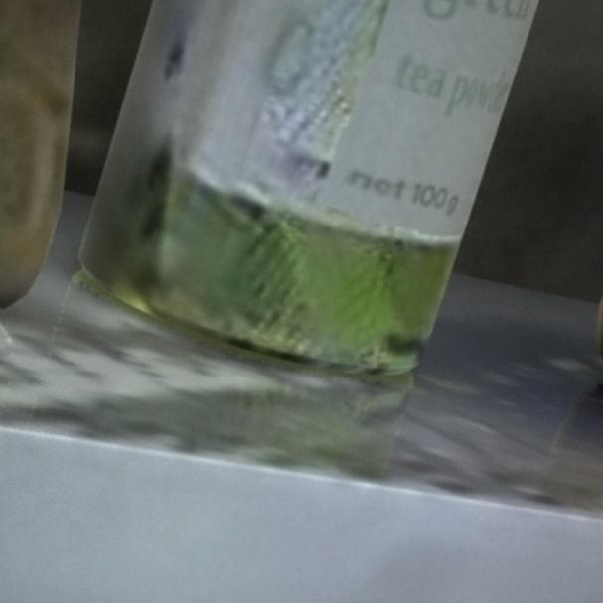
### Distance of the spot at pixel x=425, y=382 from the lens? Measure in millimetres. Tell me briefly.
Close to 458 mm.

### At what distance from the camera does the spot at pixel x=298, y=345 appear? Measure in millimetres. Answer in a sentence.
It's 432 mm away.

### I'd like the distance from the camera to the spot at pixel x=124, y=542. Measure in millimetres. Tell me briefly.
Roughly 351 mm from the viewpoint.

### Range to the spot at pixel x=338, y=567? Measure in millimetres. Tell me briefly.
Depth: 370 mm.

